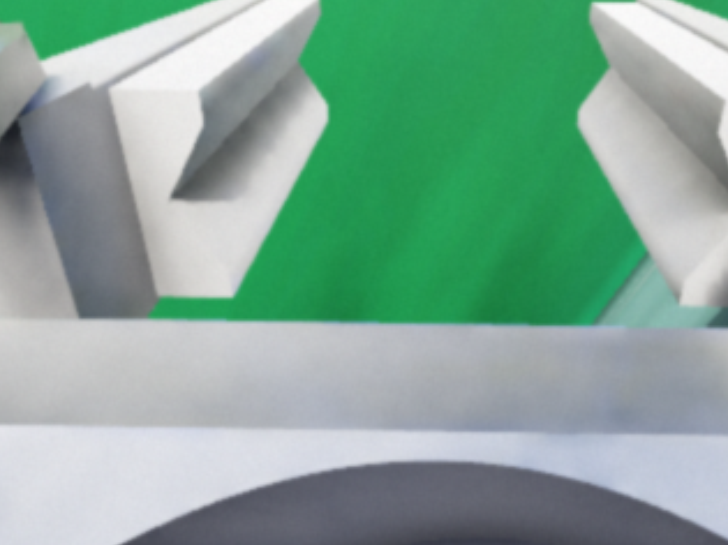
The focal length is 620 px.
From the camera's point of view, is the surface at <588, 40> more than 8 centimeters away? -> Yes
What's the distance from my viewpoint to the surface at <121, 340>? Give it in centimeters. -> 2.3
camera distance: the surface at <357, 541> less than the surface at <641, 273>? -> Yes
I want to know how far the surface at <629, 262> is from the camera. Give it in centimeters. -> 22.7
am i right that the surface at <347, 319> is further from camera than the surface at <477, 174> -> Yes
